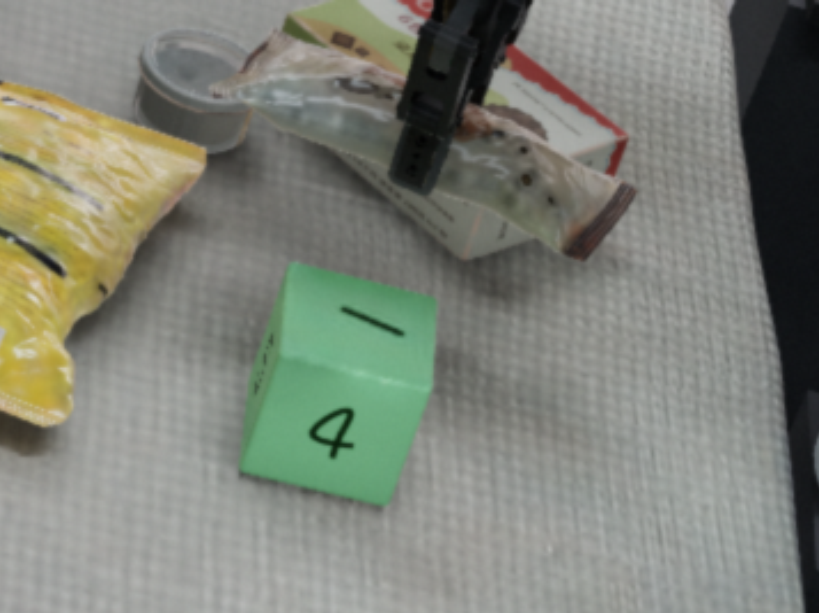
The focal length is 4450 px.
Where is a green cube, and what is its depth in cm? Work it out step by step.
Location: (315, 405)
Edge pixels: (314, 488), (366, 280)
Apparent span = sqrt((366 - 314)**2 + (488 - 280)**2) = 214 px
True span ~ 9.6 cm
Distance = focal length * true span / apparent span = 4450 * 9.6 / 214 = 199.6 cm
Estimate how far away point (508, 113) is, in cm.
215.9
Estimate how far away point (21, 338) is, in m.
1.93
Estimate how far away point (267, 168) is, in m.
2.15
